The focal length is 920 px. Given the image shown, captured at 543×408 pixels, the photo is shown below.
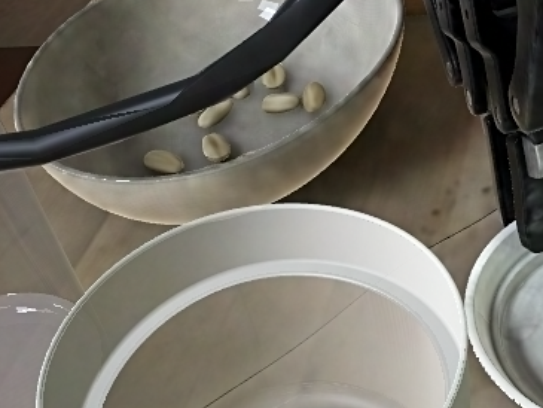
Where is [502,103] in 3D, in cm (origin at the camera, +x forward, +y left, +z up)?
(25.0, -6.4, 2.8)

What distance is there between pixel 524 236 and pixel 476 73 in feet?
0.169

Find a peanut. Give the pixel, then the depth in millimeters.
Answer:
[158,160], 358 millimeters

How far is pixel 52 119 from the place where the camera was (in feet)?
1.163

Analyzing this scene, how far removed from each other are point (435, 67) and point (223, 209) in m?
0.137

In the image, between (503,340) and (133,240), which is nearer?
(503,340)

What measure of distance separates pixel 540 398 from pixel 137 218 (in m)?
0.144

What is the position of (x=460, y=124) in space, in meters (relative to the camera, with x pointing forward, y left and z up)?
(0.358, -0.075, 0.031)

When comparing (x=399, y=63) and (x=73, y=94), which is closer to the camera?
(x=73, y=94)

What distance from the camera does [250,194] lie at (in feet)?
0.987

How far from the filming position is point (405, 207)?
32.8 centimetres

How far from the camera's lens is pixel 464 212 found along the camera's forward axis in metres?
0.319

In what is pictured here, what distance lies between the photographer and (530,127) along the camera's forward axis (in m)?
0.232

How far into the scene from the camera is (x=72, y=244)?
1.159ft

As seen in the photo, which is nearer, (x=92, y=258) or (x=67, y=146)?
(x=67, y=146)

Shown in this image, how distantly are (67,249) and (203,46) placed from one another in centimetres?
11.2

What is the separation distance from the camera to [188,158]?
364mm

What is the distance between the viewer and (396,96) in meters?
0.383
